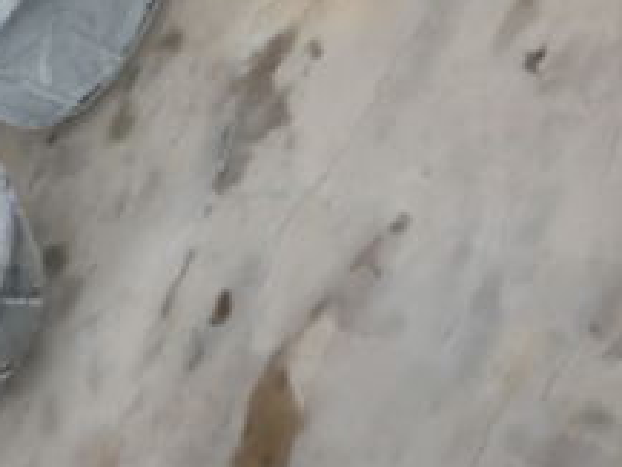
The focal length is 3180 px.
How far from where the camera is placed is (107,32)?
15.064ft

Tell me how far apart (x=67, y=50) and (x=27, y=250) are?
1.062ft

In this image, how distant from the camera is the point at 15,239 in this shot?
4407 millimetres

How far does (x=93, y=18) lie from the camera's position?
4.568 m

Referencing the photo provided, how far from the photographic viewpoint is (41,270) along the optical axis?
4.493 metres

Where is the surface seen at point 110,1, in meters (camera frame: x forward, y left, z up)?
(4.579, 0.289, 0.335)

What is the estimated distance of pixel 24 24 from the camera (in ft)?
14.798

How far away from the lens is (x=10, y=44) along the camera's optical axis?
4525 millimetres

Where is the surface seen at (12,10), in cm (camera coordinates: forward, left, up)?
(445.4, 41.8, 31.4)

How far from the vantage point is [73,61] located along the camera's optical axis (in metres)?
4.586

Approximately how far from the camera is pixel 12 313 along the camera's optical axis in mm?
4387

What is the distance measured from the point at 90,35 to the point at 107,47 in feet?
0.123

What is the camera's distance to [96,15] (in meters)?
4.569

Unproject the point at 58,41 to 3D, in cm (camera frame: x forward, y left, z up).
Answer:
(455.4, 36.2, 27.6)
